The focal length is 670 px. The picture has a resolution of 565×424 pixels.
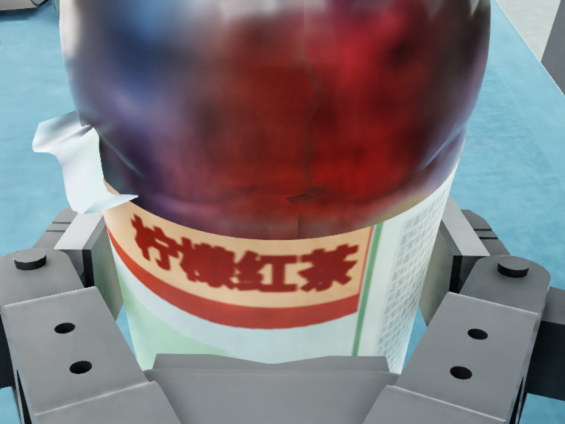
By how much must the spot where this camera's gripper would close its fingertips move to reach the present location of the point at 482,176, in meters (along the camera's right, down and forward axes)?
(0.094, -0.020, 0.152)

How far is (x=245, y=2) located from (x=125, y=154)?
1.12 inches

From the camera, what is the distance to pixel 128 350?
79 mm

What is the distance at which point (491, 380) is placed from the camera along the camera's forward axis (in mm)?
75

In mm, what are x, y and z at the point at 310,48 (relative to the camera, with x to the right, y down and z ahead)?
(3, -19, 77)

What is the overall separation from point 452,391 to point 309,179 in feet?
0.10

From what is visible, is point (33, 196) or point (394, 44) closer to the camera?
point (394, 44)

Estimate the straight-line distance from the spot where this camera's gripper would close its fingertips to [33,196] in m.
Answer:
0.17

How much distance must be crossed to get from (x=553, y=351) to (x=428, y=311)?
0.104 feet

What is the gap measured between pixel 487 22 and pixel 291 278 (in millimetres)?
46

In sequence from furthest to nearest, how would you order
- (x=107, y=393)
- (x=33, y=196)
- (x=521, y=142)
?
(x=521, y=142) → (x=33, y=196) → (x=107, y=393)

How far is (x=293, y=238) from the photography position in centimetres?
9.4

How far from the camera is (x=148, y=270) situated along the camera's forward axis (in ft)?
0.36

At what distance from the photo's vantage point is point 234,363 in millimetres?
89

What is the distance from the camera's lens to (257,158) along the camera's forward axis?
84 mm

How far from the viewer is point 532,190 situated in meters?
0.30

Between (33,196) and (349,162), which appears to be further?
(33,196)

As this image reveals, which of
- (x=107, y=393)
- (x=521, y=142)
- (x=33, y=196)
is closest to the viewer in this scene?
(x=107, y=393)

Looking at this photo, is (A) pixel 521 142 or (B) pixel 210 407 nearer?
(B) pixel 210 407

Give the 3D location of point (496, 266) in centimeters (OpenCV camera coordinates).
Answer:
(3.6, 0.9, 11.2)

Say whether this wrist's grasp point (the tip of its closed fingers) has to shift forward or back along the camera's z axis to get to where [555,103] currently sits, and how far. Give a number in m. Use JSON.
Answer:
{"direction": "forward", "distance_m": 0.196}

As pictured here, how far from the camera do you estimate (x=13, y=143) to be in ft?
1.04

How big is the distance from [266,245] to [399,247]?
0.076ft

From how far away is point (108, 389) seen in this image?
0.236 ft

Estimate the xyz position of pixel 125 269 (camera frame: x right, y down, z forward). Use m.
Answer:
(-0.028, 0.010, 0.118)

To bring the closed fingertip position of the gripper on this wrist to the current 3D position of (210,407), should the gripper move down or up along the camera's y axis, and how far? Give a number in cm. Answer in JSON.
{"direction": "down", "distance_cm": 2.0}
